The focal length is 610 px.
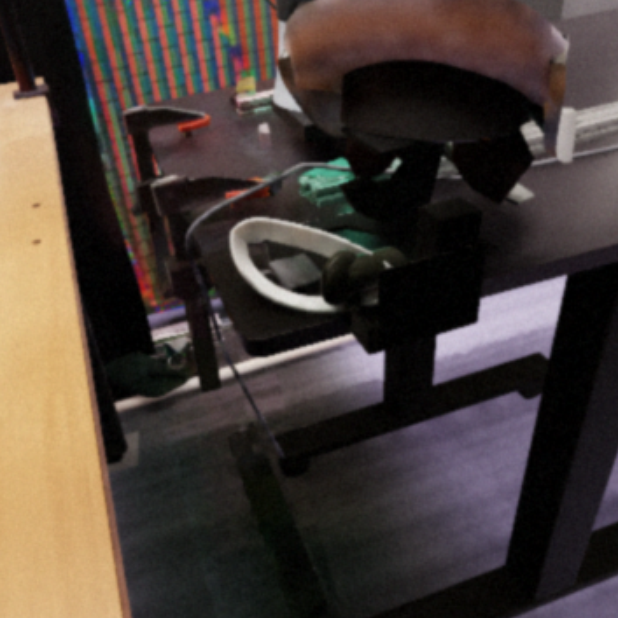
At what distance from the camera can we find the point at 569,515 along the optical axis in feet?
3.029

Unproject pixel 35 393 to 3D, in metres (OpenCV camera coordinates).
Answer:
(-0.166, 0.051, 0.354)

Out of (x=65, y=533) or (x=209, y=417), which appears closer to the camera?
(x=65, y=533)

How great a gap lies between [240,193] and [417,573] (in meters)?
0.913

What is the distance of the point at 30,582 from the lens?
0.258 metres

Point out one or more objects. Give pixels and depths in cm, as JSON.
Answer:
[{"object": "white curved band", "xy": [358, 286], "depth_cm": 41.8}]

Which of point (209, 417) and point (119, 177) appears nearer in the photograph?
point (119, 177)

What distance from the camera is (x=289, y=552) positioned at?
110.7 cm

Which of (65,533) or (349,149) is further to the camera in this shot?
(349,149)

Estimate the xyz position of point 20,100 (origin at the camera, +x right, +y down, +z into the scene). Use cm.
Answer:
(-44.8, -32.3, 88.5)

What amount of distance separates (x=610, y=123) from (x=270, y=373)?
3.708 feet

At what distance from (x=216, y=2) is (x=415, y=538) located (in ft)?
3.897

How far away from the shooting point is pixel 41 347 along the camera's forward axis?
15.33 inches

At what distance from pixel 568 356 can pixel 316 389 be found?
0.866 metres

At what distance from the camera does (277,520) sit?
1.159 m

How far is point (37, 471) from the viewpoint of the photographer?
0.306 m

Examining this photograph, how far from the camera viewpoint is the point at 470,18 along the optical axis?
1.100 feet

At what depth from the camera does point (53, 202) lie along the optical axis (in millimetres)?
574
